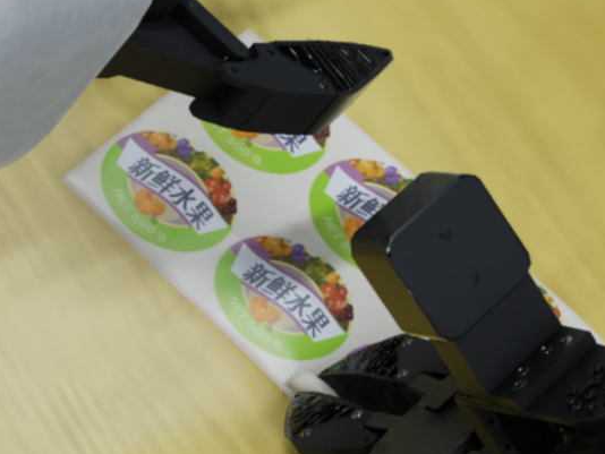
farther from lens, the spot at (505, 255) or the spot at (125, 422): the spot at (125, 422)
farther from lens, the spot at (480, 386) or the spot at (288, 391): the spot at (288, 391)
farther from lens, the spot at (538, 370) or the spot at (499, 119): the spot at (499, 119)
the spot at (221, 122) camera distance: 134 centimetres
